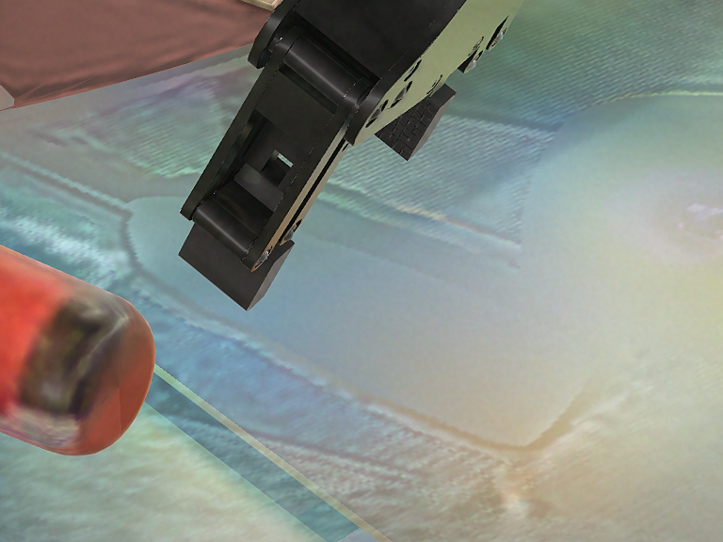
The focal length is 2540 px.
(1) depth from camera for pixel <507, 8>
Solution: 49.6 cm.
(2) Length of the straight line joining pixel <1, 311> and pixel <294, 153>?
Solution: 7.3 cm.
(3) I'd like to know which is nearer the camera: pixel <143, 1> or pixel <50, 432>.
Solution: Pixel <50, 432>.
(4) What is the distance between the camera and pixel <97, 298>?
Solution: 50.9 cm.
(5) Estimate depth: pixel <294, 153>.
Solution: 47.6 cm.
